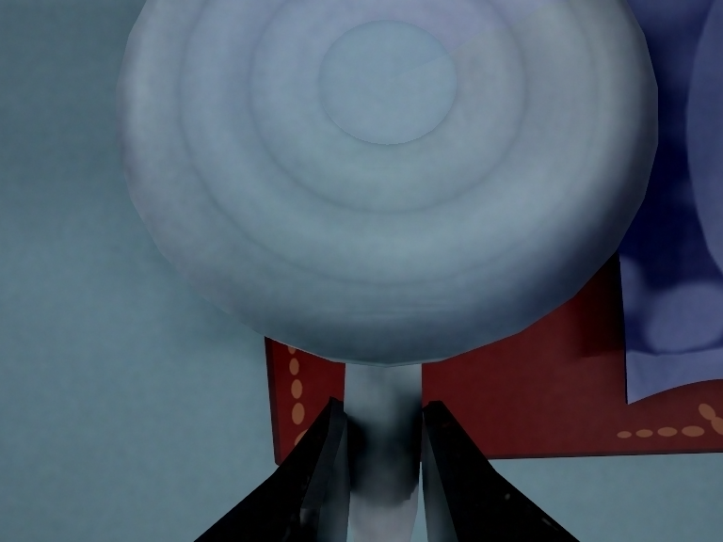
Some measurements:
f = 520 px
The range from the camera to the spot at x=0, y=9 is 7.3 in.
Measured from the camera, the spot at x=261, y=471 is 9.4 in away.
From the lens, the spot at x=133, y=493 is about 9.5 in away.
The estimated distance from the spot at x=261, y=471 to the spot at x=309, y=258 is 7.8 in.
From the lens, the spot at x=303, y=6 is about 2.9 in away.
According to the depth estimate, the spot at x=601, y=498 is 9.5 in from the camera.
